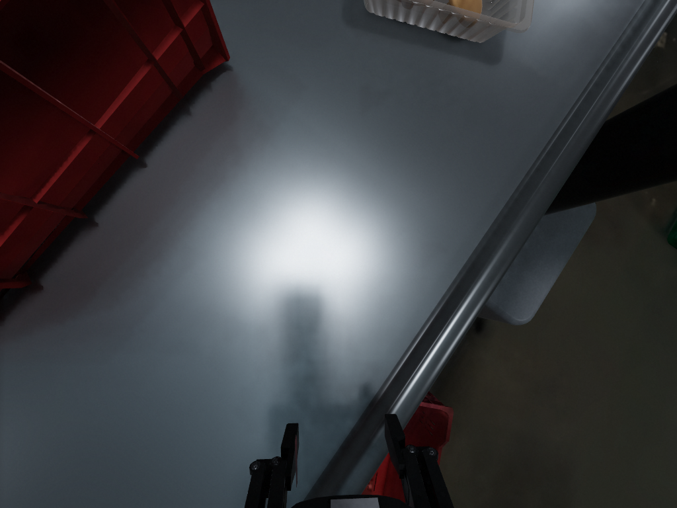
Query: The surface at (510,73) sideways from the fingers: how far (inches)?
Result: That's 7.1 in right.
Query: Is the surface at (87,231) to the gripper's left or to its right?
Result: Easy: left.
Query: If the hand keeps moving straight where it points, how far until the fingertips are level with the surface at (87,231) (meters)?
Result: Close to 0.083 m.
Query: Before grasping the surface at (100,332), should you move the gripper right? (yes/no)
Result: no
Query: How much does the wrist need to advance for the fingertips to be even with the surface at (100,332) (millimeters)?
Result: 67 mm or so.
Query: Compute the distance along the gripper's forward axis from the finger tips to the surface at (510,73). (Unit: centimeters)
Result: Still 14.6 cm.
